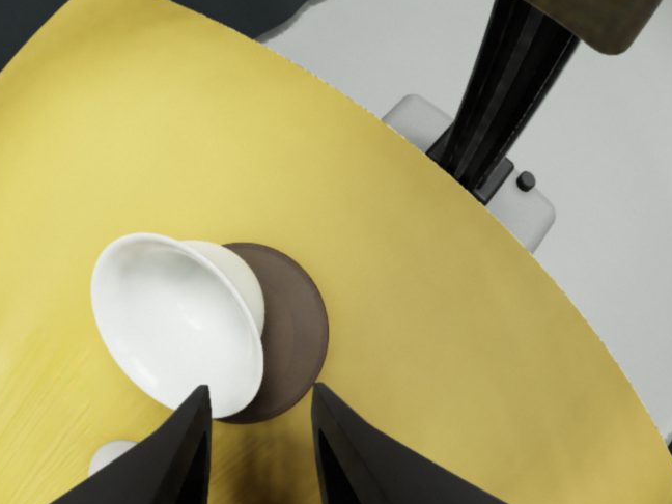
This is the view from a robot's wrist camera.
Checking: how far is the white teacup near column 143, row 297 from my camera right now?
a: 3 cm
b: 16 cm
c: 5 cm
d: 9 cm
b: 16 cm
what is distance of the spot at column 376, row 347 to the camera
a: 38 cm
b: 18 cm
c: 9 cm
d: 4 cm
b: 18 cm
Does the camera see the spot at column 367, row 205 at a greater distance than the spot at column 429, row 429?
a: Yes
b: No
a: Yes
The spot at column 337, row 82 is how far from the camera?
a: 366 cm
b: 201 cm
c: 110 cm
c: 110 cm
The spot at column 173, row 299 and the spot at column 662, row 352: which one is nearer to the camera?
a: the spot at column 662, row 352
b: the spot at column 173, row 299
b: the spot at column 173, row 299
Tell me the distance from the viewpoint to the spot at column 312, row 157.
a: 14 cm
b: 21 cm
c: 6 cm
d: 9 cm
b: 21 cm
The spot at column 662, row 352 to the white teacup near column 143, row 297, how far?
a: 259 cm
b: 73 cm
c: 138 cm
c: 138 cm
